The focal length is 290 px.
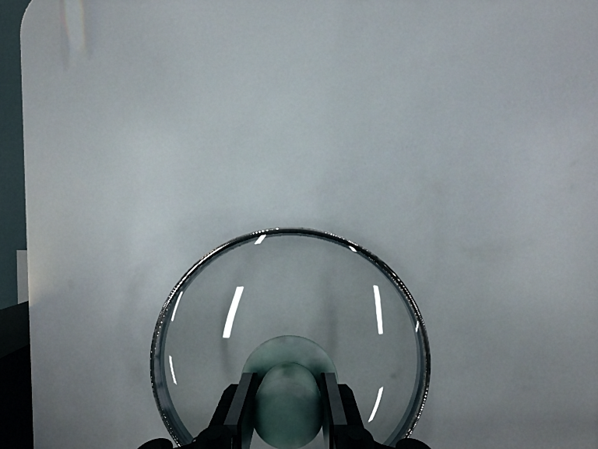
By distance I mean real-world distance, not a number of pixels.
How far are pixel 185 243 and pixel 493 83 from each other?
252mm

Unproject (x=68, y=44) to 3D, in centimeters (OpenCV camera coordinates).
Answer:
(-16.4, -12.8, 20.7)

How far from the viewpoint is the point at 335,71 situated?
8.20 inches

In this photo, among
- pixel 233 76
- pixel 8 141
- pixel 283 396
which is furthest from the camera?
pixel 8 141

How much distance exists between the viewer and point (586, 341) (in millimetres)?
217

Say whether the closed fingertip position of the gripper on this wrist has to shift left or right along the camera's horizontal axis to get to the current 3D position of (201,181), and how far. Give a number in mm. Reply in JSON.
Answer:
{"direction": "left", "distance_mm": 66}

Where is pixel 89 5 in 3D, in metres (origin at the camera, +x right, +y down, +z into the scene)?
(-0.148, -0.155, 0.205)

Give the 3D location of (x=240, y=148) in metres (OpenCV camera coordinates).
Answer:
(-0.043, -0.055, 0.210)

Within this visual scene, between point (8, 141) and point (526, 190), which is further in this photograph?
point (8, 141)

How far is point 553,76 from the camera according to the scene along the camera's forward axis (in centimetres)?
20.9

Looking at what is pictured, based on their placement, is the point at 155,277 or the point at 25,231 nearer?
the point at 155,277

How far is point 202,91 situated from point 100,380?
22.7cm

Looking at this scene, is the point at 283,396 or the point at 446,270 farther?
the point at 446,270

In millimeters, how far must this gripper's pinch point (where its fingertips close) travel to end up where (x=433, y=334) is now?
132

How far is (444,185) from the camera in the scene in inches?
8.35

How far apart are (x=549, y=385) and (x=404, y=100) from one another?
239mm

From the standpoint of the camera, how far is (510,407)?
219 mm

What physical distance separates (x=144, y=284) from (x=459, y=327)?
0.236 meters

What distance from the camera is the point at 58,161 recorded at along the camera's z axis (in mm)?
210

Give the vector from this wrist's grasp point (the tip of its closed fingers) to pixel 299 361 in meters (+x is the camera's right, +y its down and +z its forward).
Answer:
(0.005, -0.015, 0.007)

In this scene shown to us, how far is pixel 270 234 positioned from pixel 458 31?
19.9cm

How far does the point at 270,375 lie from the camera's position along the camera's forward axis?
0.134 m

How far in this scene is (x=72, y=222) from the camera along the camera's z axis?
0.212 m

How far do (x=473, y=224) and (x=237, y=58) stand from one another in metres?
0.210

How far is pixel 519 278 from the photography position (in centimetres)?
21.5

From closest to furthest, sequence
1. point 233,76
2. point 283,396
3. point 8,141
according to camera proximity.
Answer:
point 283,396
point 233,76
point 8,141

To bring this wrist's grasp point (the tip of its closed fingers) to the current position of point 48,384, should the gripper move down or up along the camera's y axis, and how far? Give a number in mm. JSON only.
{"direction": "down", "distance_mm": 37}
